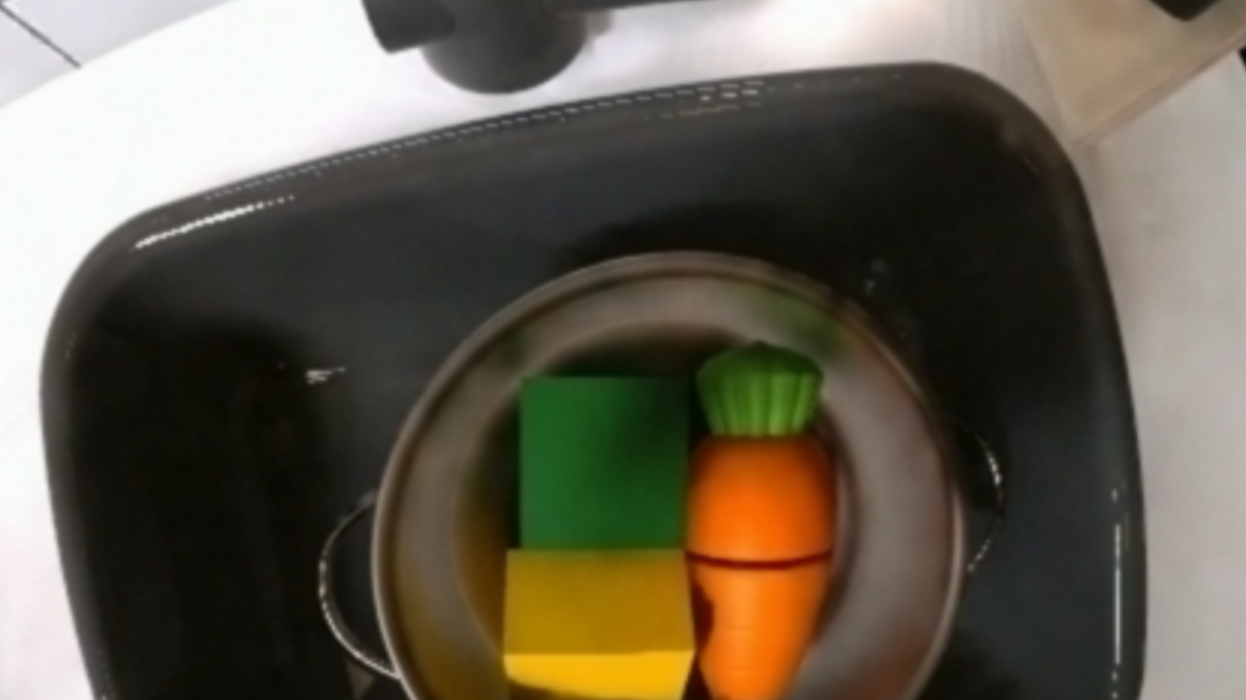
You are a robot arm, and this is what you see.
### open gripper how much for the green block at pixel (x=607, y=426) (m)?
0.04 m wide.

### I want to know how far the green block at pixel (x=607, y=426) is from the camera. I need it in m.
It's about 0.14 m away.

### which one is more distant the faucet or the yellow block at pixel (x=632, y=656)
The yellow block, I'd say.

